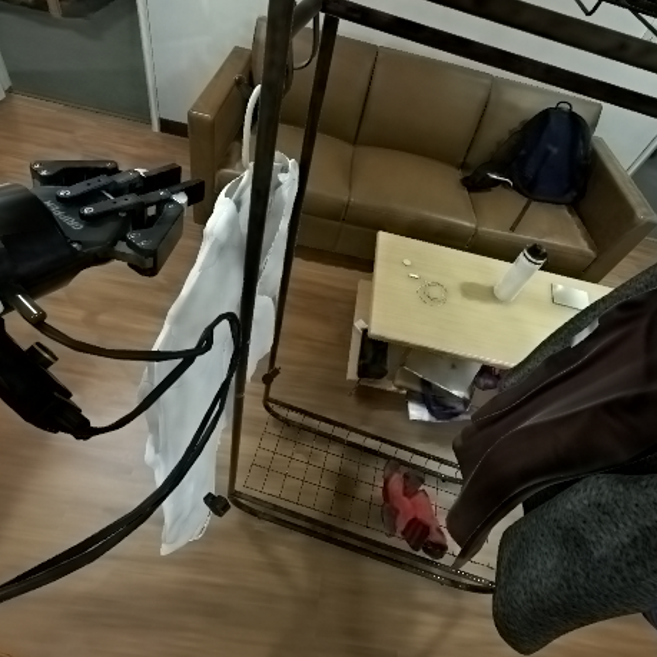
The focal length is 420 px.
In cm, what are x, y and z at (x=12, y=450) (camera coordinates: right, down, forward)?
(-98.6, 33.5, 144.9)

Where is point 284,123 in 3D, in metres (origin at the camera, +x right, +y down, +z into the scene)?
(-0.227, -1.078, 1.950)

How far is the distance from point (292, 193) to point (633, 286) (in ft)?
2.253

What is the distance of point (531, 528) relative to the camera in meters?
0.740

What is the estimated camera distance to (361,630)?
1397 millimetres

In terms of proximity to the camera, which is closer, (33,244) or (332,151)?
(33,244)

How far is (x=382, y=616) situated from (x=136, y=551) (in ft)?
2.423

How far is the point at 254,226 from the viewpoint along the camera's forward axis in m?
0.440

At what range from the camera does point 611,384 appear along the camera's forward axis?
0.658m

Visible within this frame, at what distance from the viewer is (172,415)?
0.494 meters

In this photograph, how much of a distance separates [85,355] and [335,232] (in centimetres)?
110.9

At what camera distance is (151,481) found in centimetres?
147.8

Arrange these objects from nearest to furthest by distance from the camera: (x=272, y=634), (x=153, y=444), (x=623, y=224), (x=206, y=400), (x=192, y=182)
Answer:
(x=192, y=182)
(x=153, y=444)
(x=206, y=400)
(x=272, y=634)
(x=623, y=224)

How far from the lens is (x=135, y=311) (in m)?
1.762

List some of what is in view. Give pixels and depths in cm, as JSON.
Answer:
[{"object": "clothes rack", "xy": [623, 45], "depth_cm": 22.8}, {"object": "backpack", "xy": [538, 165], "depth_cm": 181.9}, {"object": "red gloves", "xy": [405, 503], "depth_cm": 137.6}, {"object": "white water bottle", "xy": [530, 265], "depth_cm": 136.4}]

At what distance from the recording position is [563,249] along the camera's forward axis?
180.6cm

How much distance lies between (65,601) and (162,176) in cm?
137.5

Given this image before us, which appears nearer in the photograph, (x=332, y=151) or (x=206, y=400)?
(x=206, y=400)
